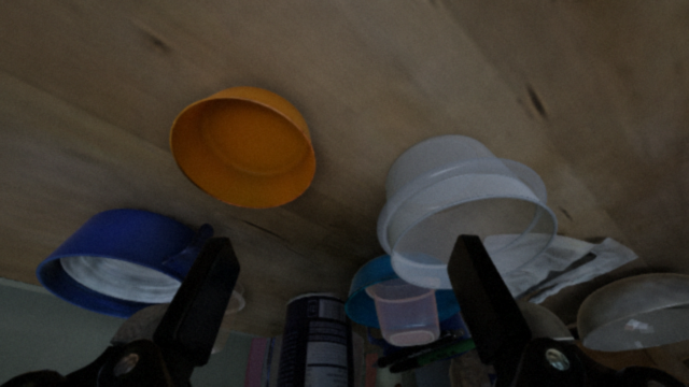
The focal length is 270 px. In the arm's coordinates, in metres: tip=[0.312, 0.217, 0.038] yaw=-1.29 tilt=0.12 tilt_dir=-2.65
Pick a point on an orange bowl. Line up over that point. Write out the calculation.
Orange bowl: pixel (252, 144)
Where the gripper would land: (340, 134)
Gap right in the picture ≈ -0.057 m
Gap up in the picture ≈ -0.006 m
Picture right, in the arm's axes = (cos(yaw), sin(yaw)) = (cos(-1.29), sin(-1.29)) = (0.277, -0.961)
Picture up, in the arm's axes = (-sin(yaw), cos(yaw)) = (0.961, 0.277)
Move = gap right * picture right + gap up * picture up = -0.057 * (0.277, -0.961) + (-0.006) * (0.961, 0.277) = (-0.022, 0.053) m
Goal = tip + move = (0.312, 0.217) + (-0.022, 0.053) = (0.290, 0.270) m
Length of the move = sqrt((-0.022)^2 + 0.053^2) = 0.057 m
Lined up already (within 0.02 m)? 0.057 >= 0.02, so no
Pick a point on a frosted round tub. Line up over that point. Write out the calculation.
Frosted round tub: pixel (417, 239)
Where the gripper would land: (340, 134)
Gap right in the picture ≈ 0.056 m
Gap up in the picture ≈ -0.071 m
Picture right, in the arm's axes = (cos(yaw), sin(yaw)) = (cos(-1.29), sin(-1.29)) = (0.277, -0.961)
Picture up, in the arm's axes = (-sin(yaw), cos(yaw)) = (0.961, 0.277)
Move = gap right * picture right + gap up * picture up = 0.056 * (0.277, -0.961) + (-0.071) * (0.961, 0.277) = (-0.053, -0.073) m
Goal = tip + move = (0.312, 0.217) + (-0.053, -0.073) = (0.259, 0.144) m
Length of the move = sqrt((-0.053)^2 + (-0.073)^2) = 0.090 m
Lined up already (within 0.02 m)? 0.090 >= 0.02, so no
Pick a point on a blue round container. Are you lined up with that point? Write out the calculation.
Blue round container: pixel (127, 227)
Where the gripper would land: (340, 134)
Gap right in the picture ≈ -0.154 m
Gap up in the picture ≈ -0.061 m
Picture right, in the arm's axes = (cos(yaw), sin(yaw)) = (cos(-1.29), sin(-1.29)) = (0.277, -0.961)
Picture up, in the arm's axes = (-sin(yaw), cos(yaw)) = (0.961, 0.277)
Move = gap right * picture right + gap up * picture up = -0.154 * (0.277, -0.961) + (-0.061) * (0.961, 0.277) = (-0.101, 0.131) m
Goal = tip + move = (0.312, 0.217) + (-0.101, 0.131) = (0.211, 0.348) m
Length of the move = sqrt((-0.101)^2 + 0.131^2) = 0.165 m
Lined up (within 0.02 m)? 0.165 >= 0.02, so no
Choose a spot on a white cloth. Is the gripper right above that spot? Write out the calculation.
White cloth: pixel (564, 252)
Where the gripper would land: (340, 134)
Gap right in the picture ≈ 0.209 m
Gap up in the picture ≈ -0.122 m
Picture right, in the arm's axes = (cos(yaw), sin(yaw)) = (cos(-1.29), sin(-1.29)) = (0.277, -0.961)
Picture up, in the arm's axes = (-sin(yaw), cos(yaw)) = (0.961, 0.277)
Move = gap right * picture right + gap up * picture up = 0.209 * (0.277, -0.961) + (-0.122) * (0.961, 0.277) = (-0.059, -0.235) m
Goal = tip + move = (0.312, 0.217) + (-0.059, -0.235) = (0.253, -0.018) m
Length of the move = sqrt((-0.059)^2 + (-0.235)^2) = 0.242 m
Lined up (within 0.02 m)? 0.242 >= 0.02, so no
